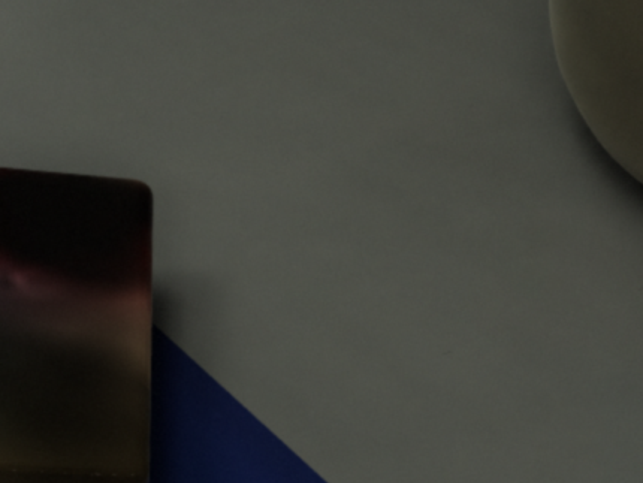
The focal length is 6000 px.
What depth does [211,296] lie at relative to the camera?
0.610 metres

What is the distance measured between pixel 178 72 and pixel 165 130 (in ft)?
0.037

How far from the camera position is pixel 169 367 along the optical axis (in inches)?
23.59

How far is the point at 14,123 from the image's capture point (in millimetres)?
630

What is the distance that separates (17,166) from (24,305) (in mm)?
43

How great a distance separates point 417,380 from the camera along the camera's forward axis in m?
0.603

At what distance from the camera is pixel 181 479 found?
1.919 feet

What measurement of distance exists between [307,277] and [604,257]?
0.032m

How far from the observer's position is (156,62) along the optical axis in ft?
2.108

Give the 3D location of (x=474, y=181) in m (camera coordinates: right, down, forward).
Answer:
(0.016, -0.006, 0.632)

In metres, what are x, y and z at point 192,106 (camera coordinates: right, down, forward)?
(-0.014, -0.014, 0.637)

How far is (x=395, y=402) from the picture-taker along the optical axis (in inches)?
23.59

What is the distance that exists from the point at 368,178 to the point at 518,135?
0.76 inches

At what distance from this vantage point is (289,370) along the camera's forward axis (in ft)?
1.973

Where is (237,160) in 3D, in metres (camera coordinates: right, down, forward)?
(-0.009, -0.008, 0.630)

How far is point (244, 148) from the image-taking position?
631mm
